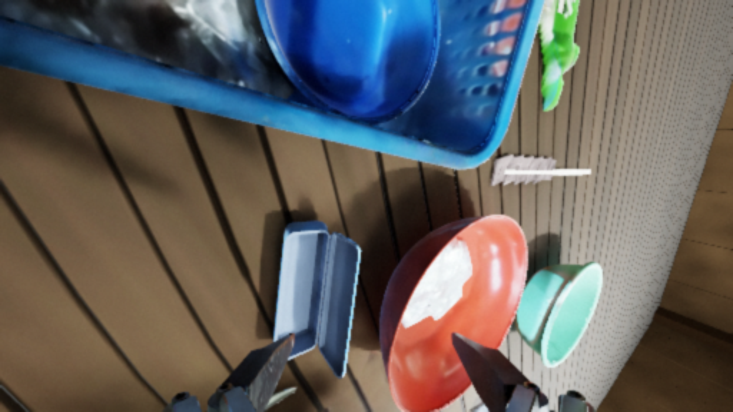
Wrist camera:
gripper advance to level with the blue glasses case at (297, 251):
4 inches
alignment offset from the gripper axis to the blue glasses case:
Left by 3 inches, up by 2 inches
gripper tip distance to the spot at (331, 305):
5 inches
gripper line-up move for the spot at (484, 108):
Right by 4 inches, up by 7 inches
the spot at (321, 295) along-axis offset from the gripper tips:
4 inches
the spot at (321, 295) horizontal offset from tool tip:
Left by 2 inches
